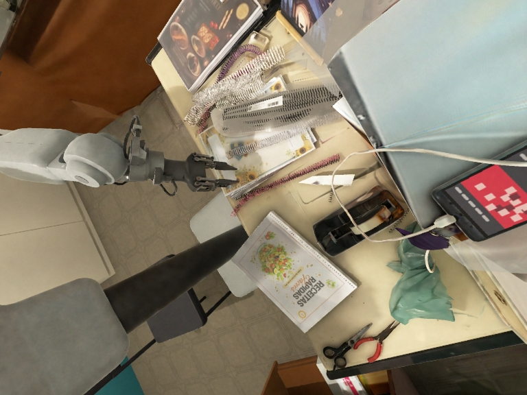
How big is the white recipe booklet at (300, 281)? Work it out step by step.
Actual span: about 29.6 cm
Opposite edges: (249, 237), (332, 309)
Span in the image = sqrt((332 - 249)^2 + (309 - 237)^2) = 110 px
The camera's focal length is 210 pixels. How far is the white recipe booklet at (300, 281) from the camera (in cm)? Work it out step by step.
Distance from the camera = focal length * actual span / span in the image = 210 * 29.6 / 110 = 56.5 cm
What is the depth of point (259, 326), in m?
1.533
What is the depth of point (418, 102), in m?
0.266
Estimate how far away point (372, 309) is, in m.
0.547
